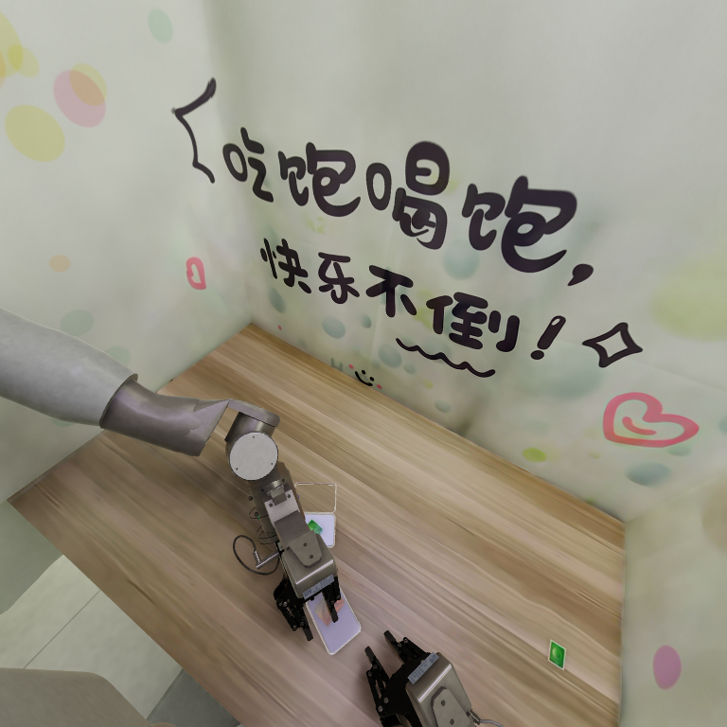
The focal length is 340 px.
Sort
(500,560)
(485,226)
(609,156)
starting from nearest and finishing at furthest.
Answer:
(609,156)
(485,226)
(500,560)

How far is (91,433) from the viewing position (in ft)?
2.244

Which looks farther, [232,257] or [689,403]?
[232,257]

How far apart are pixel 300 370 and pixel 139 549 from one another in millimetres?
471

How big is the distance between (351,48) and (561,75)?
25.7cm

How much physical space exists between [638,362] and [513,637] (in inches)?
18.61

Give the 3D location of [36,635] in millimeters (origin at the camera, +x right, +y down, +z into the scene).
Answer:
(-974, 810, 1025)

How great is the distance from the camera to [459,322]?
57.9 cm

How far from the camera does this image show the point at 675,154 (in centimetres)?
34.8

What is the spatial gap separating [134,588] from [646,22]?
0.916 metres

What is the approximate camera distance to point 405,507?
0.672 m

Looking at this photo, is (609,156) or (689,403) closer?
(609,156)

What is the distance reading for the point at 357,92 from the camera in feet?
1.521

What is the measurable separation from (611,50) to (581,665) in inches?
31.55

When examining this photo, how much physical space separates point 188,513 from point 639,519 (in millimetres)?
843

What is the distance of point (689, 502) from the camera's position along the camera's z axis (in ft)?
1.850

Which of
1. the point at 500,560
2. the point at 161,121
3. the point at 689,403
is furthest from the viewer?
the point at 500,560

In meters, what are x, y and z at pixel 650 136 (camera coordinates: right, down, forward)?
(0.288, -0.227, 0.345)

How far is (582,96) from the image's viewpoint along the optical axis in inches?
13.60

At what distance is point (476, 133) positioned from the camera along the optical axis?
0.414 m

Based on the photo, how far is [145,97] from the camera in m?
0.506

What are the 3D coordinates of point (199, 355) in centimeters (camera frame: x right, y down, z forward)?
(-40.7, -2.0, 85.2)

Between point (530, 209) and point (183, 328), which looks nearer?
point (530, 209)
